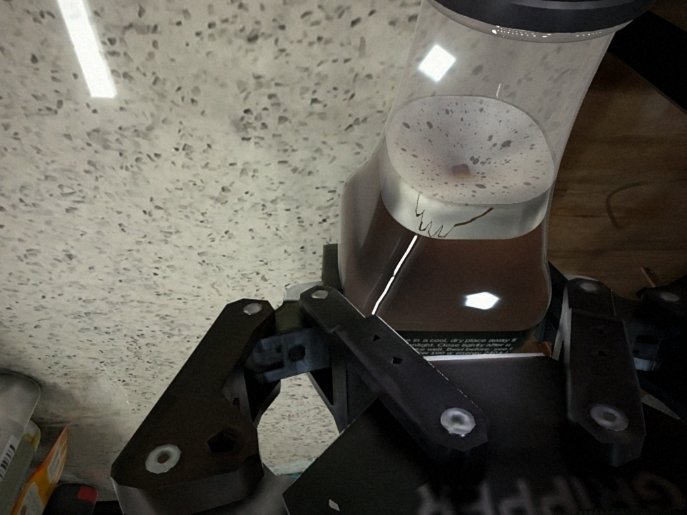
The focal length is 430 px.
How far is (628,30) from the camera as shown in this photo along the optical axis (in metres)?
0.787

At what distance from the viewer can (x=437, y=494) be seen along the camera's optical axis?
0.222 ft

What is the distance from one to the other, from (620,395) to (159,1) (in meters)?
0.167

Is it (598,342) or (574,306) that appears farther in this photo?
(574,306)

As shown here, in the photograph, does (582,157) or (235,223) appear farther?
(582,157)

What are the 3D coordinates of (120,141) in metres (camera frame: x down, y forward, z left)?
(-0.047, 0.175, 0.091)

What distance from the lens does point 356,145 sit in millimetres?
183

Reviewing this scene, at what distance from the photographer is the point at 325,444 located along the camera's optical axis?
16.37 inches

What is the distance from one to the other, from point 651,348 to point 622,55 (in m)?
0.873

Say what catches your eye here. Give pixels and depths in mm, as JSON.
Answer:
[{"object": "yellow package", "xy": [41, 489], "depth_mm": 345}]

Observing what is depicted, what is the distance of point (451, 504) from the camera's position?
67mm

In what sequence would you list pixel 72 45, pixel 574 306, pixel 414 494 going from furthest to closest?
pixel 72 45 → pixel 574 306 → pixel 414 494

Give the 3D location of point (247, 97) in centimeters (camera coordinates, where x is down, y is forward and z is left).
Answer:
(-6.2, 16.5, 3.7)

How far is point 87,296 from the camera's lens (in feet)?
0.791

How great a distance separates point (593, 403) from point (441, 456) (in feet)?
0.097

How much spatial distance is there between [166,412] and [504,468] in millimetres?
61

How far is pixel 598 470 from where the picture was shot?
0.070m

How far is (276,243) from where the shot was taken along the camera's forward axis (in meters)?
0.221
